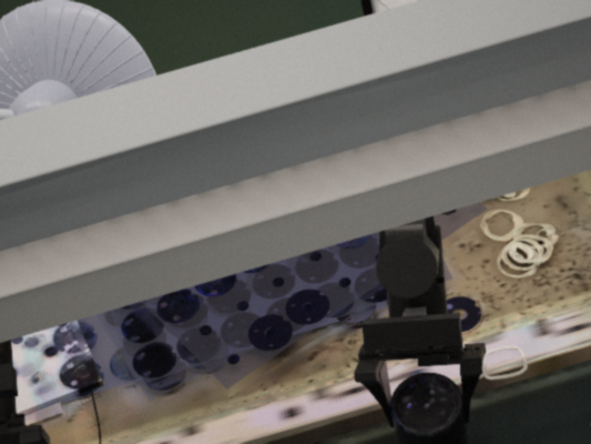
<question>Tell me how far into the scene the translucent sheet at (143, 335) sits, measured from the camera.
A. 407 cm B. 73 cm C. 229 cm D. 129 cm</question>
<answer>C</answer>
<question>Measure how far the translucent sheet at (143, 335) and pixel (506, 114) are from each other.
A. 81 cm B. 244 cm C. 141 cm</question>
<answer>C</answer>
<question>Which object lies further away from the lens, pixel (232, 155) or pixel (584, 432)?
A. pixel (232, 155) B. pixel (584, 432)</question>
<answer>B</answer>
<question>Distance from pixel (391, 439) to pixel (431, 260)?
A. 32 cm B. 69 cm</question>
<answer>A</answer>
